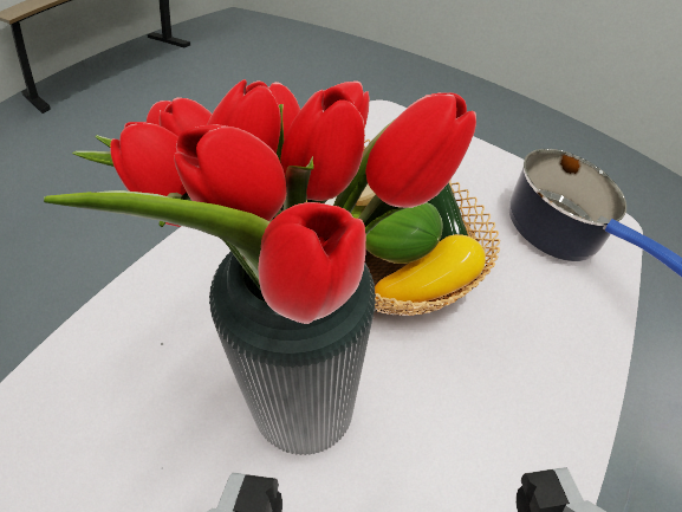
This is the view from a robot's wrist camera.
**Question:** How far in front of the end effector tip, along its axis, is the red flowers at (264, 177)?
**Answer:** 4.0 cm

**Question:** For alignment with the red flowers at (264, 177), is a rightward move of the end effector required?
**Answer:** no

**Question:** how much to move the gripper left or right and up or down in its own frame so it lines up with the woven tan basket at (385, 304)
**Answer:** 0.2 cm left and 6.1 cm down

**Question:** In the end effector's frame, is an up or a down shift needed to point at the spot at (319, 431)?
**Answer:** down

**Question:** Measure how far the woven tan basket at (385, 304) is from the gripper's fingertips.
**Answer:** 28.5 cm

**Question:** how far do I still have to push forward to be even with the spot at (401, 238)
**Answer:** 30.9 cm

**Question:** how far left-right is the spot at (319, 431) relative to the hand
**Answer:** 5.2 cm left

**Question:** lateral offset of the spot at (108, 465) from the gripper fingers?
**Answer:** 26.1 cm left

